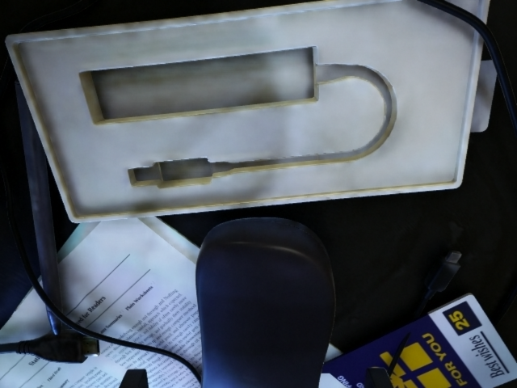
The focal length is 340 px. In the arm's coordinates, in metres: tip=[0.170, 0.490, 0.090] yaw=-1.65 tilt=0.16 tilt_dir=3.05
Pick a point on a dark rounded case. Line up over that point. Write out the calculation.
Dark rounded case: pixel (266, 285)
Where the gripper would land: (257, 312)
Gap right in the image ≈ 0.005 m
Gap up in the image ≈ 0.016 m
Image right, in the arm's axes = (cos(yaw), sin(yaw)) = (cos(-1.65), sin(-1.65)) = (-0.079, -0.997)
Image up, in the arm's axes = (-sin(yaw), cos(yaw)) = (0.997, -0.079)
Move = gap right × image right + gap up × image up = 0.005 × (-0.079, -0.997) + 0.016 × (0.997, -0.079) = (0.016, -0.006) m
Goal = tip + move = (0.170, 0.490) + (0.016, -0.006) = (0.186, 0.484) m
Length of the move = √(0.016² + (-0.006)²) = 0.017 m
Lined up before moving (within 0.02 m)? 0.017 < 0.02, so yes
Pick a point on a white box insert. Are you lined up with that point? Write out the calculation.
White box insert: pixel (234, 73)
Where the gripper would land: (257, 312)
Gap right in the image ≈ -0.011 m
Gap up in the image ≈ 0.114 m
Image right, in the arm's axes = (cos(yaw), sin(yaw)) = (cos(-1.65), sin(-1.65)) = (-0.079, -0.997)
Image up, in the arm's axes = (-sin(yaw), cos(yaw)) = (0.997, -0.079)
Move = gap right × image right + gap up × image up = -0.011 × (-0.079, -0.997) + 0.114 × (0.997, -0.079) = (0.115, 0.002) m
Goal = tip + move = (0.170, 0.490) + (0.115, 0.002) = (0.285, 0.492) m
Length of the move = √(0.115² + 0.002²) = 0.115 m
Lined up (within 0.02 m)? 0.115 ≥ 0.02, so no
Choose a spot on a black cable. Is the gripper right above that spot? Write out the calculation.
Black cable: pixel (29, 272)
Where the gripper would land: (257, 312)
Gap right in the image ≈ -0.134 m
Gap up in the image ≈ 0.005 m
Image right, in the arm's axes = (cos(yaw), sin(yaw)) = (cos(-1.65), sin(-1.65)) = (-0.079, -0.997)
Image up, in the arm's axes = (-sin(yaw), cos(yaw)) = (0.997, -0.079)
Move = gap right × image right + gap up × image up = -0.134 × (-0.079, -0.997) + 0.005 × (0.997, -0.079) = (0.016, 0.133) m
Goal = tip + move = (0.170, 0.490) + (0.016, 0.133) = (0.186, 0.623) m
Length of the move = √(0.016² + 0.133²) = 0.134 m
Lined up (within 0.02 m)? 0.134 ≥ 0.02, so no
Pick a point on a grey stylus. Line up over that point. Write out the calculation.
Grey stylus: pixel (47, 243)
Where the gripper would land: (257, 312)
Gap right in the image ≈ -0.122 m
Gap up in the image ≈ 0.021 m
Image right, in the arm's axes = (cos(yaw), sin(yaw)) = (cos(-1.65), sin(-1.65)) = (-0.079, -0.997)
Image up, in the arm's axes = (-sin(yaw), cos(yaw)) = (0.997, -0.079)
Move = gap right × image right + gap up × image up = -0.122 × (-0.079, -0.997) + 0.021 × (0.997, -0.079) = (0.031, 0.120) m
Goal = tip + move = (0.170, 0.490) + (0.031, 0.120) = (0.201, 0.610) m
Length of the move = √(0.031² + 0.120²) = 0.124 m
Lined up before moving (within 0.02 m)? 0.124 ≥ 0.02, so no
